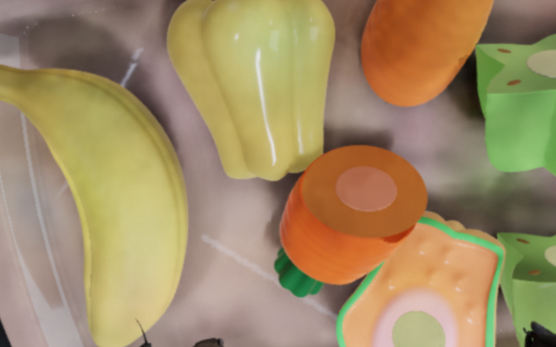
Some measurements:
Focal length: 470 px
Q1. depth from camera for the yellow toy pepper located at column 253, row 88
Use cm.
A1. 12.9cm.

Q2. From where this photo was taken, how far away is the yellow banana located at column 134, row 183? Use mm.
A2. 132mm.

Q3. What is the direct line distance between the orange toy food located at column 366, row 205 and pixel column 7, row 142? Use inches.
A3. 4.5in.

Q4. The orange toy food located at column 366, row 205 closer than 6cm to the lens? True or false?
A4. False.

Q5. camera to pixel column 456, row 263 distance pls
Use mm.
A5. 147mm.

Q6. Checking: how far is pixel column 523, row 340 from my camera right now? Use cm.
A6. 14.3cm.

